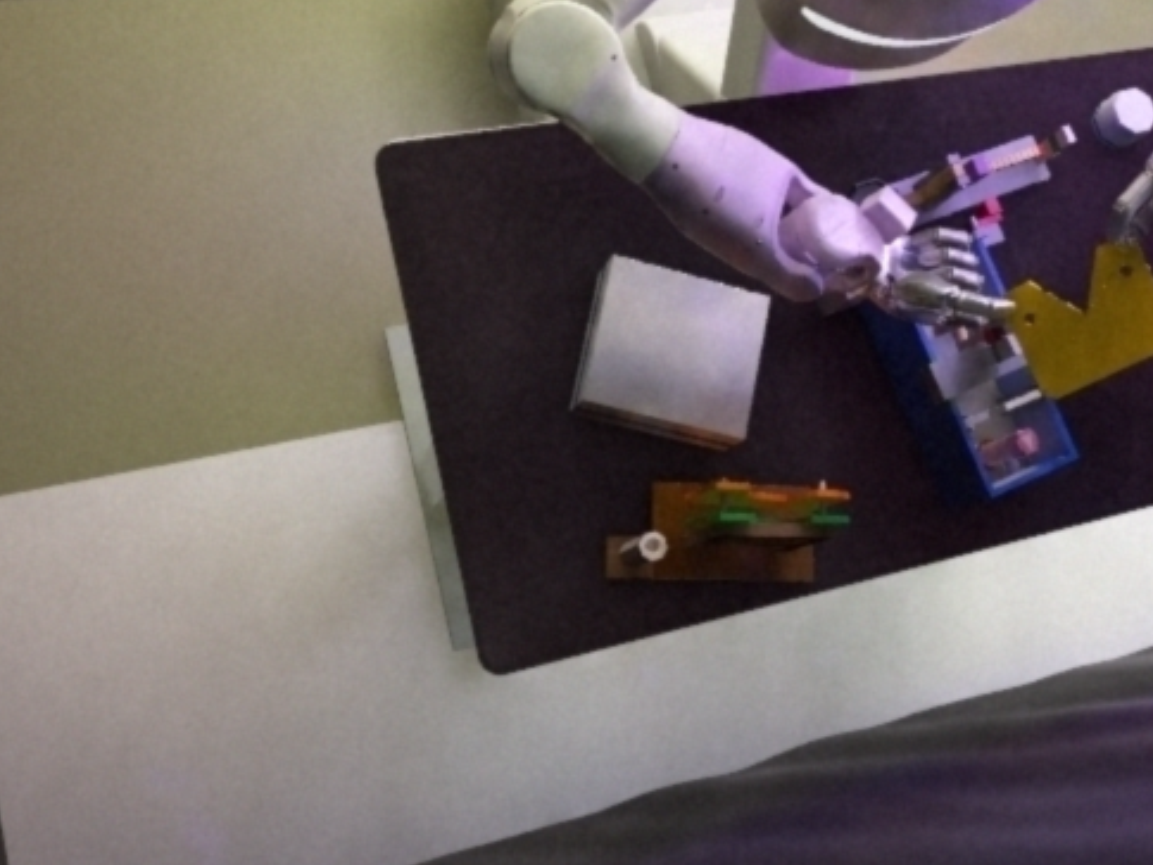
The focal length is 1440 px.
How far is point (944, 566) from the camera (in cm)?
253.5
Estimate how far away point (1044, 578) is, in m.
2.594
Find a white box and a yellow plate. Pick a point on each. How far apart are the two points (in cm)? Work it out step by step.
White box: at (685, 352), depth ≈ 158.5 cm
Yellow plate: at (1092, 355), depth ≈ 144.5 cm
Difference in the image plane ≈ 41.6 cm
Depth difference = 158.5 − 144.5 = 14.0 cm
Distance = √(difference in the image plane² + depth difference²) = √(41.6² + 14.0²) = 43.9 cm
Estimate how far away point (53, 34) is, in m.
2.230
